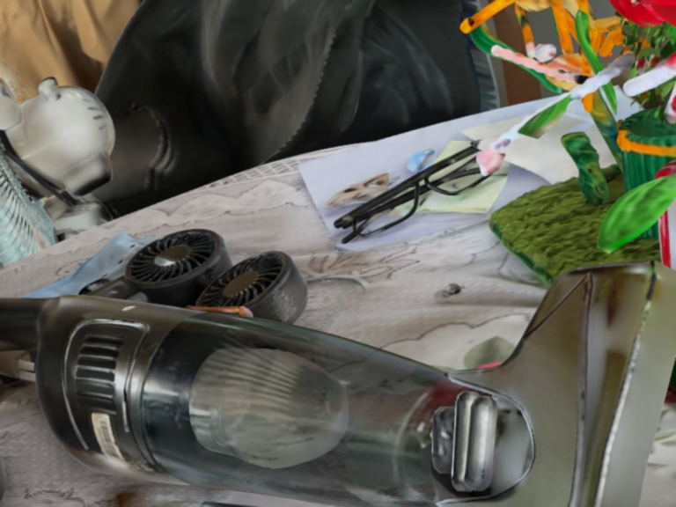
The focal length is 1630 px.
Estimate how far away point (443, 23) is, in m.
1.667
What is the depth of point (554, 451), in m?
0.806
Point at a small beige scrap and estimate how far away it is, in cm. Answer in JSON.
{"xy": [365, 188], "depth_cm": 136.3}
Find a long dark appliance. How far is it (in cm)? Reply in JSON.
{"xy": [87, 379], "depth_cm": 99.4}
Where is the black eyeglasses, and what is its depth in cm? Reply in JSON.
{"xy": [448, 172], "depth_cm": 133.8}
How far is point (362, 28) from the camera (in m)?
1.636
